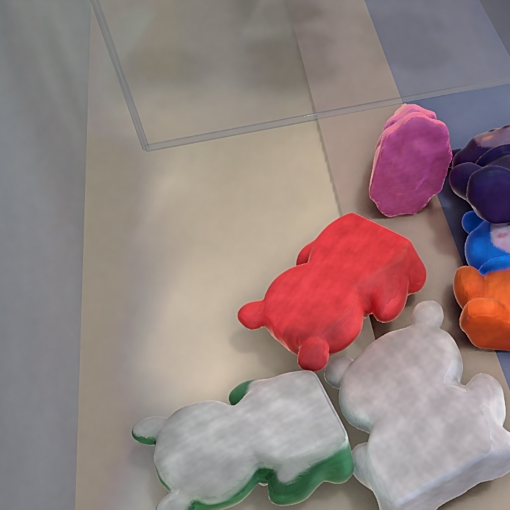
Tip to tip, the pink toy located at [405, 172] measures about 1.5 in.
The pink toy located at [405, 172] is roughly 1.0 in across.
